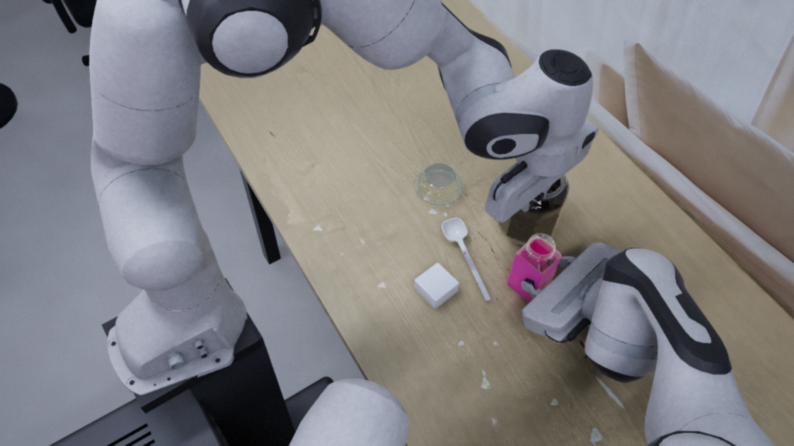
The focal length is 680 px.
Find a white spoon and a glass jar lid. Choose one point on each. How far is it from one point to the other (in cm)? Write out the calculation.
White spoon: at (452, 233), depth ≈ 125.8 cm
Glass jar lid: at (443, 183), depth ≈ 127.3 cm
Difference in the image plane ≈ 9.4 cm
Depth difference = 127.3 - 125.8 = 1.5 cm
Total distance = √(difference in the image plane² + depth difference²) = √(9.4² + 1.5²) = 9.5 cm
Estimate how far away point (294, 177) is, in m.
1.336
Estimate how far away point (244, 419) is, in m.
1.322
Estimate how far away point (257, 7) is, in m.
0.582
